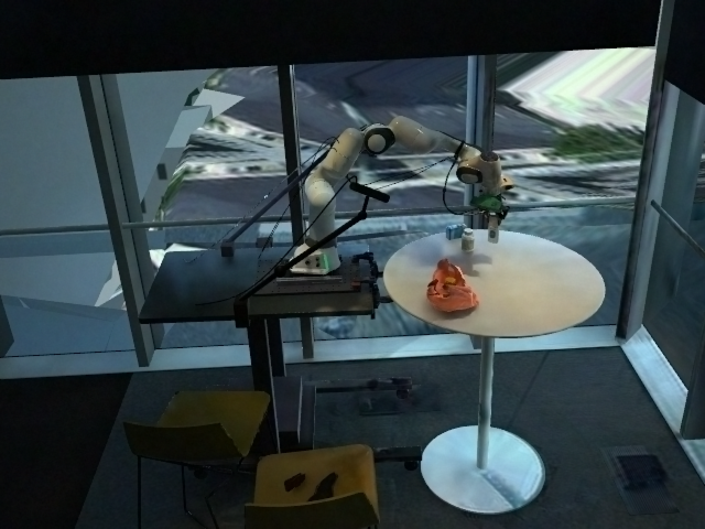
**Question:** Determine the distance from the spot at (646, 208) to the yellow seat at (209, 439). Tell me briefly.
**Answer:** My estimate is 2.71 m.

**Question:** Looking at this photo, what's the depth of the orange container at (459, 300)? Tell me briefly.
**Answer:** Around 2.87 m.

**Question:** Work out how far the yellow seat at (209, 439) is from the camera's viewpoint. Tell me briefly.
**Answer:** 2.63 m, roughly.

**Question:** Estimate how far from the lens the spot at (257, 362) is. Tell me briefly.
**Answer:** 3.33 m.

**Question:** depth from camera for the spot at (324, 362)
Tell me briefly.
**Answer:** I'd say 4.50 m.

